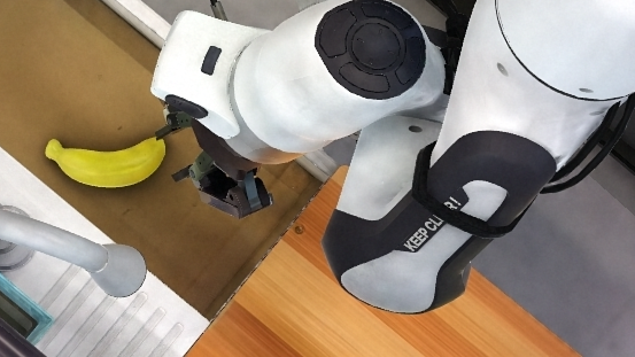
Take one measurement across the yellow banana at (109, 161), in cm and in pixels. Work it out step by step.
Actual size ≈ 8.5 cm
Endpoints: (57, 163), (161, 161)
Size in pixels = √((161 − 57)² + (163 − 161)²) = 104 px
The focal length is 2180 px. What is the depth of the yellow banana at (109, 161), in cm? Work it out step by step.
Depth = focal length × actual size / size in pixels = 2180 × 8.5 / 104 = 178.2 cm
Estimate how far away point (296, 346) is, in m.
1.679
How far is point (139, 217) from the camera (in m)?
1.793
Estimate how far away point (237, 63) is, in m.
1.498
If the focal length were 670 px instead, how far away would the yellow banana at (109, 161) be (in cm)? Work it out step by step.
Depth = focal length × actual size / size in pixels = 670 × 8.5 / 104 = 54.8 cm
